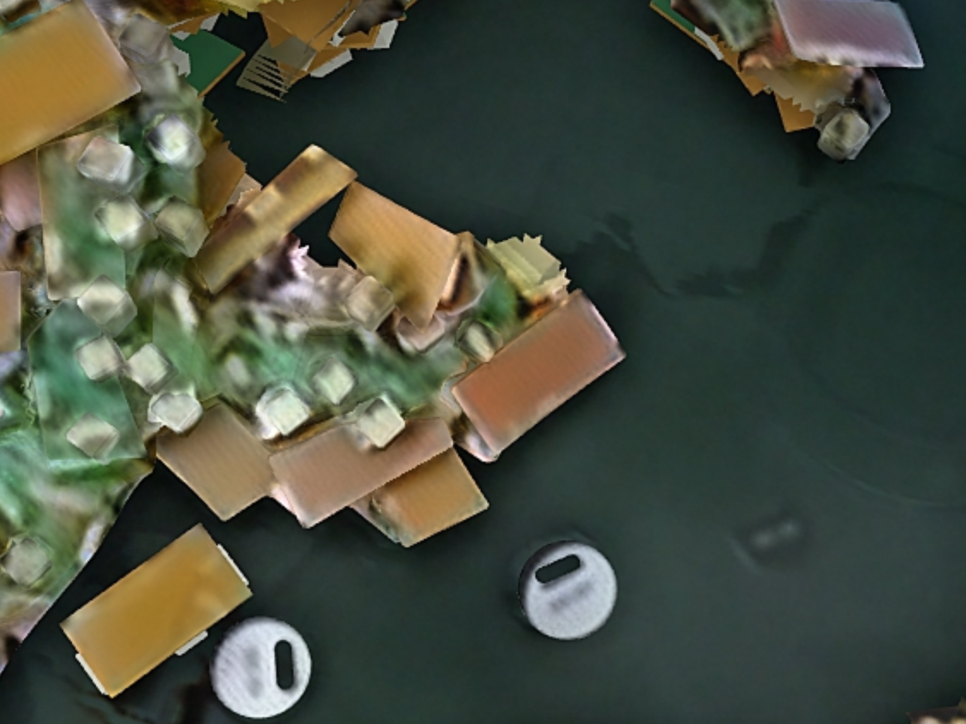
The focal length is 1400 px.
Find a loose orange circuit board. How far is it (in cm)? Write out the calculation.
Pixel: (199, 570)
Edge pixels: (82, 666), (231, 559)
Apparent size = sqrt((231 - 82)^2 + (666 - 559)^2) = 183 px
Physical size: about 3.0 cm
Depth = focal length * physical size / apparent size = 1400 * 3.0 / 183 = 23.0 cm
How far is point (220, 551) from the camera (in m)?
0.24
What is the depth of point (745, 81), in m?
0.26
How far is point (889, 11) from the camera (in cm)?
26.0
